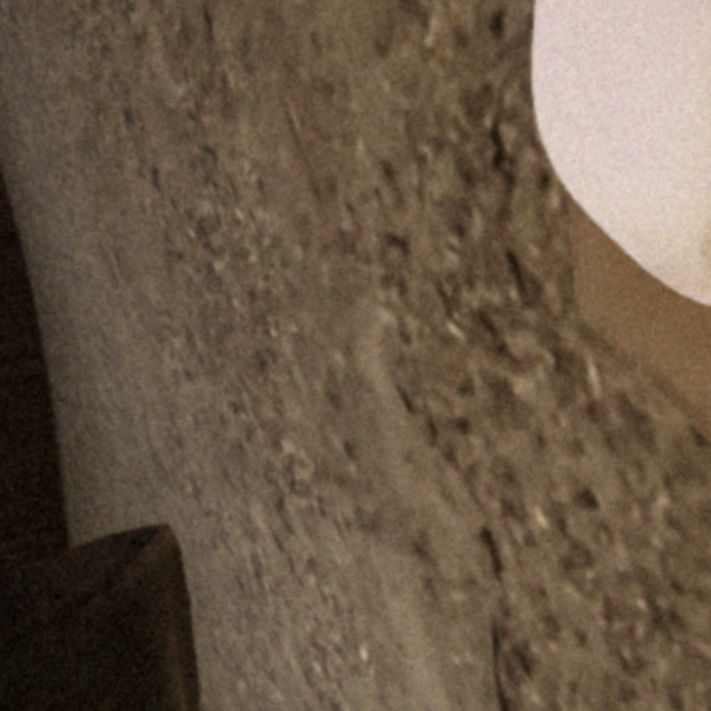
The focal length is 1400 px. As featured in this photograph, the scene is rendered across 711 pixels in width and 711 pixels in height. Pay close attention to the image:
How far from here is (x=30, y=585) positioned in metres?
0.061

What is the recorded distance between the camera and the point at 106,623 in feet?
0.197

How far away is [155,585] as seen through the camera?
0.224ft

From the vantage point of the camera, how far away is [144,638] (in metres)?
0.065

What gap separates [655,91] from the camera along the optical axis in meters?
0.168

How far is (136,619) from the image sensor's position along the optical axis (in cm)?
6.4
